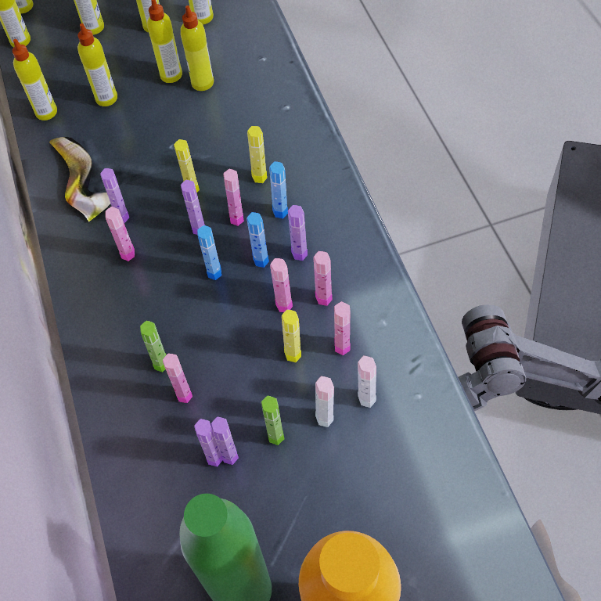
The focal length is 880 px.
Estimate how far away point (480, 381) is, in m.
0.915
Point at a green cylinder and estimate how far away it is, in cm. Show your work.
Pixel: (225, 531)
Edge pixels: (187, 563), (257, 539)
Size in pixels = √((257 − 187)² + (563 − 539)²) = 74 px
Actual size ≈ 5.1 cm
Depth = focal length × actual size ÷ size in pixels = 880 × 5.1 ÷ 74 = 60.6 cm
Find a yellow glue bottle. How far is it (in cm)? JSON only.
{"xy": [163, 33], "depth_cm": 99.2}
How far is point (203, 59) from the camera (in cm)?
100.5
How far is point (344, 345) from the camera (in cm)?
83.5
